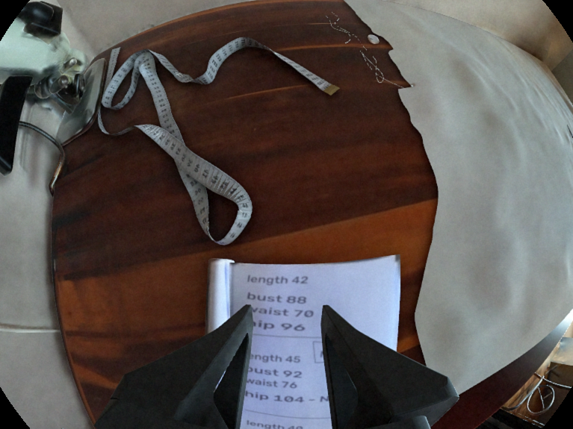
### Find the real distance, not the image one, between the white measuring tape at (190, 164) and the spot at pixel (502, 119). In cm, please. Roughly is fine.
45 centimeters

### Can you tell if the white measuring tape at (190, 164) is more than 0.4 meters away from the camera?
no

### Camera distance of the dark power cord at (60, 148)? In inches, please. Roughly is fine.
It's 8 inches away.

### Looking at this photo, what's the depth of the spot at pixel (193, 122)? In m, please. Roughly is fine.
It's 0.22 meters away.

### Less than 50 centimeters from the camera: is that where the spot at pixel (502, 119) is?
yes

